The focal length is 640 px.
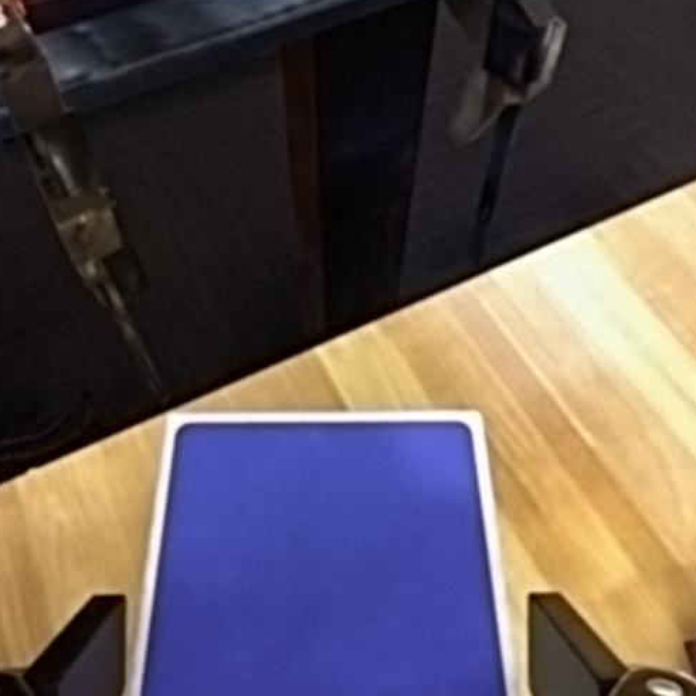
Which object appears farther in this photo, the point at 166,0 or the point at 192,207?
the point at 192,207

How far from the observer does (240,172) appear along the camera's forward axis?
1.262 metres

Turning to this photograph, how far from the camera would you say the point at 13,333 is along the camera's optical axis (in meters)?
1.067

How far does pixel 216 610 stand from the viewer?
4.86 inches

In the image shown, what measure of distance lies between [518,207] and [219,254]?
573 mm

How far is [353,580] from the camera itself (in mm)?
127

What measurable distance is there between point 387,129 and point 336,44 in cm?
8.3

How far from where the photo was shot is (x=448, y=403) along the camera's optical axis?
0.738ft

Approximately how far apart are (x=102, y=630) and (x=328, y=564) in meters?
0.045

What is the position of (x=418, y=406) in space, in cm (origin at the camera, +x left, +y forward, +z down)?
(-2.4, 22.4, 2.0)

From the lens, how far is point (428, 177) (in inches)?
49.71

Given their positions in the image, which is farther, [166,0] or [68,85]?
[166,0]

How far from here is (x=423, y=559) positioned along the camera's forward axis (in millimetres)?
129

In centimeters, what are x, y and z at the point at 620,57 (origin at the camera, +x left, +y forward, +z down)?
(-62.3, 146.2, -66.6)

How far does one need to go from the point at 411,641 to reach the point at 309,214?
39.9 centimetres

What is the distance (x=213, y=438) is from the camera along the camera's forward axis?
0.461ft

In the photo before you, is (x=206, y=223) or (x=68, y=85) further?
(x=206, y=223)

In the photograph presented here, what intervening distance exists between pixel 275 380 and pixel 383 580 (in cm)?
11.1

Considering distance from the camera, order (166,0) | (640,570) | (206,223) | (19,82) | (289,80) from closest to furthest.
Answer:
(640,570) < (19,82) < (166,0) < (289,80) < (206,223)

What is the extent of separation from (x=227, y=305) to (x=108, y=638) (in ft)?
3.272

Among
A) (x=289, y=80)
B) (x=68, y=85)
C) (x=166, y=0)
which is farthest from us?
(x=289, y=80)

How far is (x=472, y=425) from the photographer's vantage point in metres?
0.144

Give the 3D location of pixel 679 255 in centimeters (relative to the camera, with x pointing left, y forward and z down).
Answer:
(-13.3, 25.9, -3.7)
